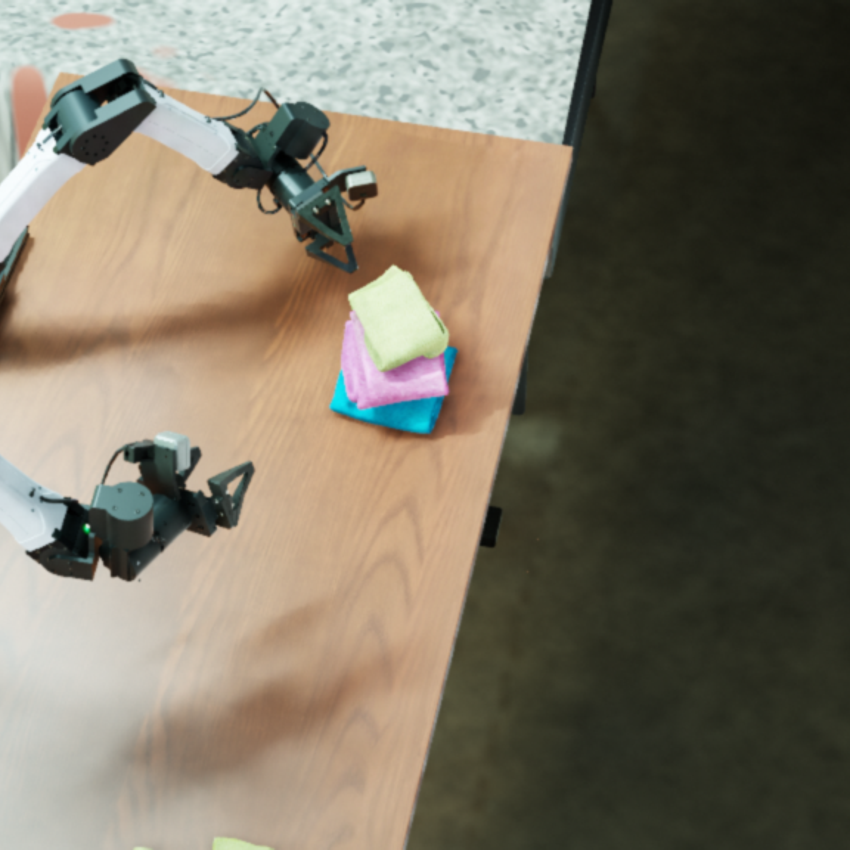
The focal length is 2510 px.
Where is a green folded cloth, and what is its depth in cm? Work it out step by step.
Location: (396, 323)
Opposite edges: (365, 343), (427, 302)
Size in the image = √((427 - 365)² + (343 - 302)²) = 74 px
Real size ≈ 10.0 cm
Depth = focal length × real size / size in the image = 2510 × 10.0 / 74 = 339.2 cm
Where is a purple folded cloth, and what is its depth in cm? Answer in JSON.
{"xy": [391, 387], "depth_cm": 335.2}
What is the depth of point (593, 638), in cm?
407.9
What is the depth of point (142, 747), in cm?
307.5
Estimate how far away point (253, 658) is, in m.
3.159
